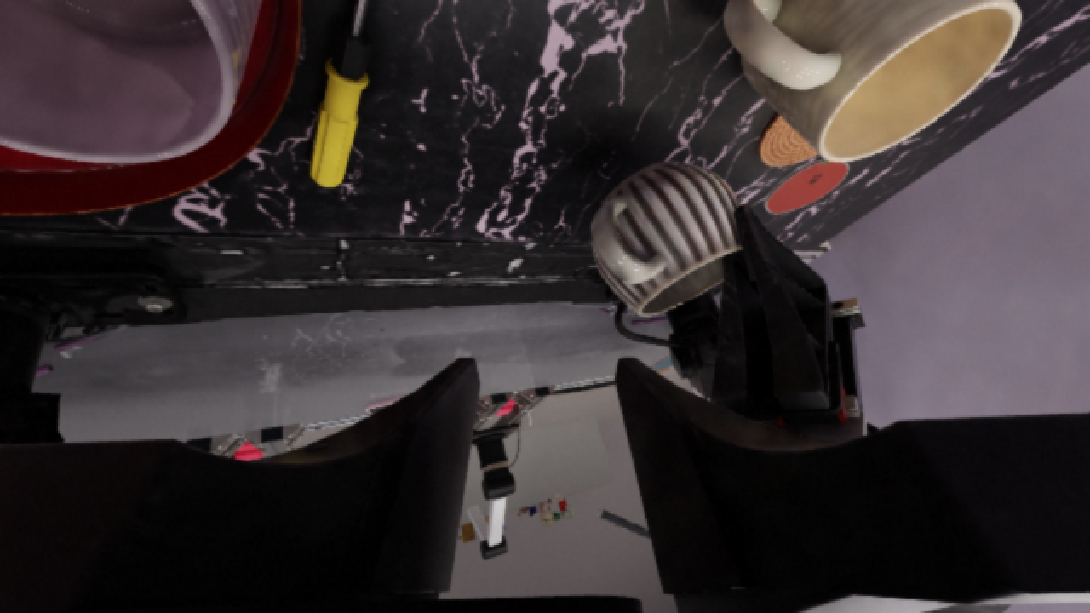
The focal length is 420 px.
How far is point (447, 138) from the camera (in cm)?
27.9
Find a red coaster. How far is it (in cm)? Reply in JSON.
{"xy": [818, 176], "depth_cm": 43.8}
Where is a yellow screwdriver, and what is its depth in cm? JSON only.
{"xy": [331, 138], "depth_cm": 23.6}
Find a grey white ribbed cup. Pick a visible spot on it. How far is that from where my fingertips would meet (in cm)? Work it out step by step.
Where the fingertips would meet: pixel (545, 354), depth ≈ 14.4 cm
Grey white ribbed cup: pixel (680, 244), depth ≈ 24.3 cm
Ahead = object depth - fingertip depth = 24.3 - 14.4 = 9.9 cm
Right of the fingertips ≈ 7.9 cm
Down from the fingertips ≈ -5.3 cm
Straight-line distance = √(ahead² + right² + down²) = √(9.9² + 7.9² + (-5.3)²) = 13.7 cm
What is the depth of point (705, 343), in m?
0.46
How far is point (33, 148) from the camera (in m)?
0.13
